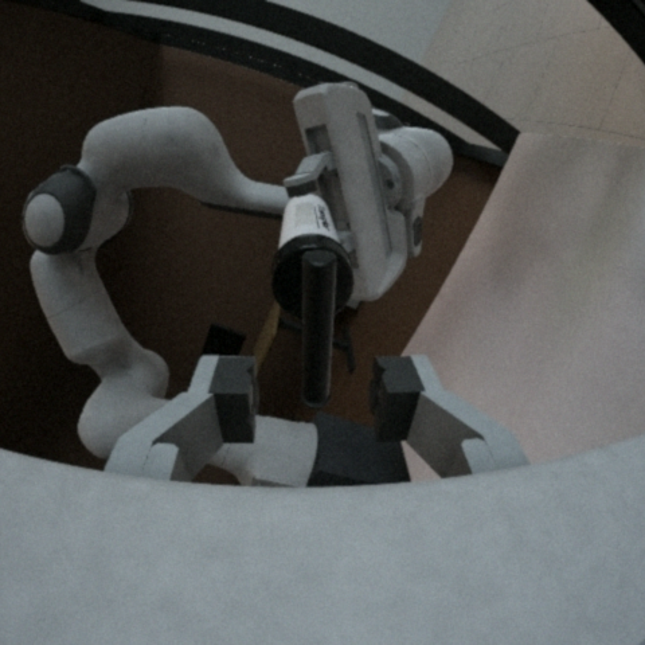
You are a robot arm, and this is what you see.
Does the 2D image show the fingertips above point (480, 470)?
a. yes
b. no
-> a
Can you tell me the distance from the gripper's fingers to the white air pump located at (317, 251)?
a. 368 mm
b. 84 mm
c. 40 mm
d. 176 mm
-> c
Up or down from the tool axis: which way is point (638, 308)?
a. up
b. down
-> b
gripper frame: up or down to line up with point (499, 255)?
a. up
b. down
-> b
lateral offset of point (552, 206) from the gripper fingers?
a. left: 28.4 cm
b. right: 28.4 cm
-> b
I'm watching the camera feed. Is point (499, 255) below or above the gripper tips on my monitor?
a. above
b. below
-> a
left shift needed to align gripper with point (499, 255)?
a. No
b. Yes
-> a
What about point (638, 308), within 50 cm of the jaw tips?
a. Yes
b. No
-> a
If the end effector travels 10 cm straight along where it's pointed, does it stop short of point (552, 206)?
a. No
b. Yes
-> b
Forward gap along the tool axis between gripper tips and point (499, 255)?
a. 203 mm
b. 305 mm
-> b
